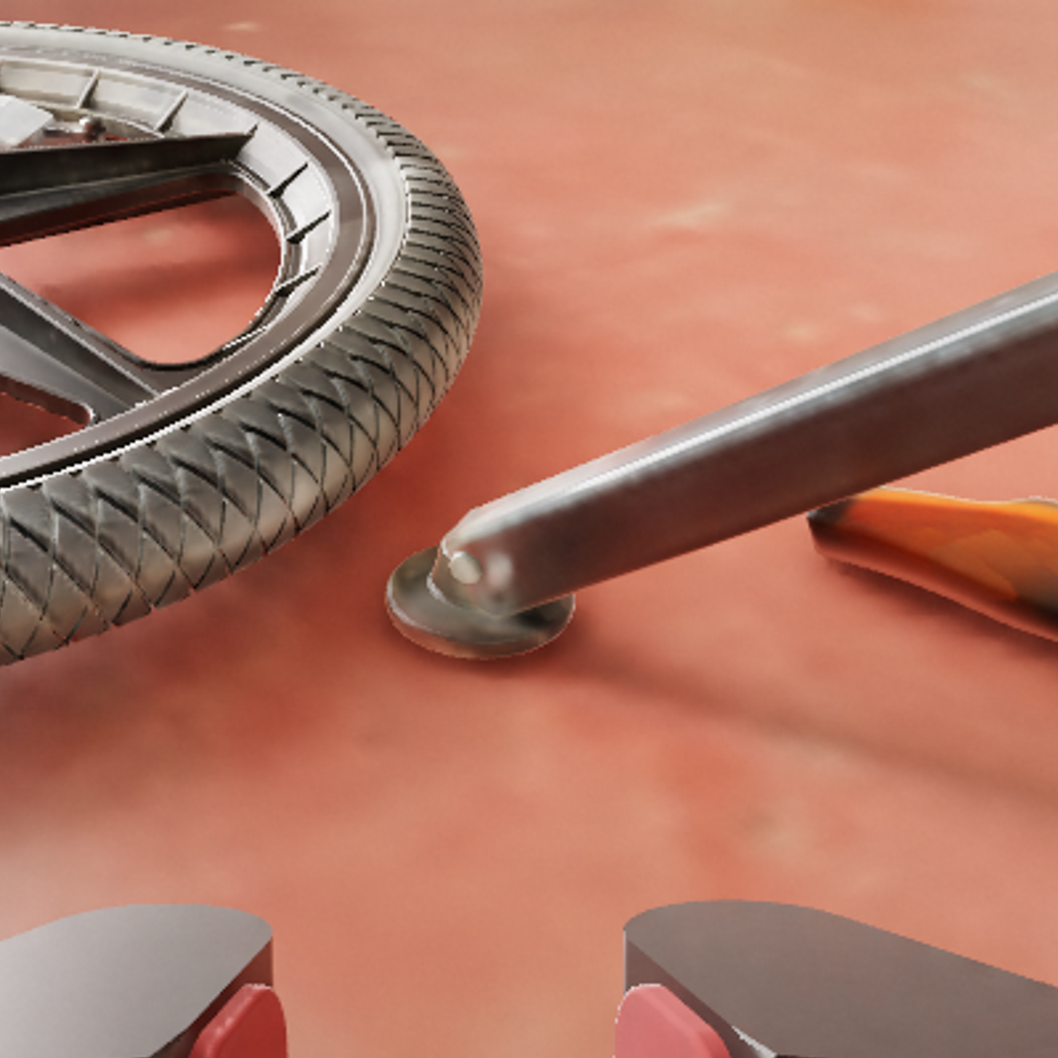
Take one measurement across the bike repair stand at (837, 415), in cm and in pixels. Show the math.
Physical size ≈ 3.1 cm
Edge pixels: (819, 368), (868, 490)
Apparent size = √((868 - 819)² + (490 - 368)²) = 131 px
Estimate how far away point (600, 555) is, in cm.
44.0
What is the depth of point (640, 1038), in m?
0.16
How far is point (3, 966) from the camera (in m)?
0.17
